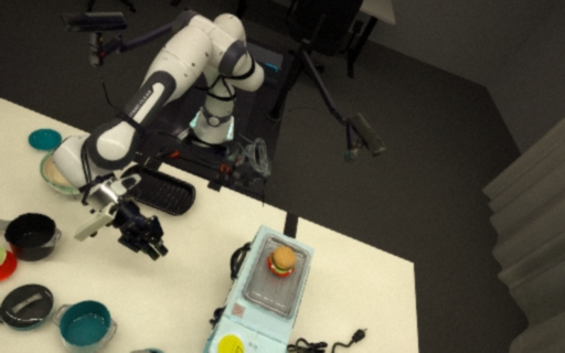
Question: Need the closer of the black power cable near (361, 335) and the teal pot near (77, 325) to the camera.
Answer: The teal pot

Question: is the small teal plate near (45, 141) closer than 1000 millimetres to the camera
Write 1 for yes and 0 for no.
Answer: 0

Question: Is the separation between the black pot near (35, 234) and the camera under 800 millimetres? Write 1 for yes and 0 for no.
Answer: 0

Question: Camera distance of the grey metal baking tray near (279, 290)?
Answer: 1063 millimetres

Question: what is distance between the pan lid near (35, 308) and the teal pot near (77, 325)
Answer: 110 millimetres

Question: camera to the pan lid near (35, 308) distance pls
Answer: 972 millimetres

